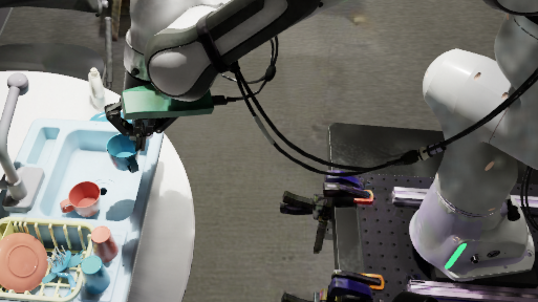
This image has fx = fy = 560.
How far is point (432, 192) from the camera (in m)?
0.96
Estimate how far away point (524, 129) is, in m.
0.74
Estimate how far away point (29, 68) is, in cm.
180.8
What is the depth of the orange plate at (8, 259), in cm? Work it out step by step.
True span ≈ 9.6 cm
Opposite edges: (19, 232), (19, 292)
Span in pixels = 292 - 232 = 60 px
Distance from the camera = focal length · true span / span in pixels = 560 · 9.6 / 60 = 89.6 cm
